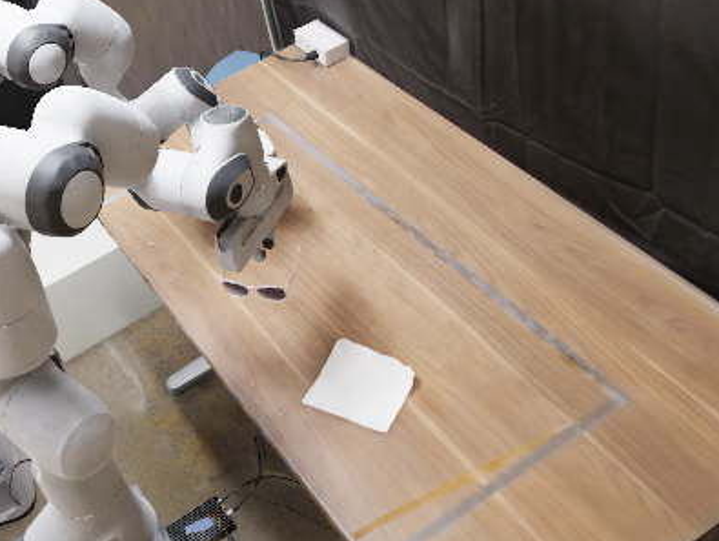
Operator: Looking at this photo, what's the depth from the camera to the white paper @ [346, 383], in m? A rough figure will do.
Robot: 1.6
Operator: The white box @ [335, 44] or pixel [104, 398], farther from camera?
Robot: pixel [104, 398]
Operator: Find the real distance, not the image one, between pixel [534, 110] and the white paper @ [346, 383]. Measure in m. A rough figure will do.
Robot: 0.6
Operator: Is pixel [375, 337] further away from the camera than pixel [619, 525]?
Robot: Yes.
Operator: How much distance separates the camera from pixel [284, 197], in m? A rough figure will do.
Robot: 1.6
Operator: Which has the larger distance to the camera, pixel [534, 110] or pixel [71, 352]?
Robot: pixel [71, 352]
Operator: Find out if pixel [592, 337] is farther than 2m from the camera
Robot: No.
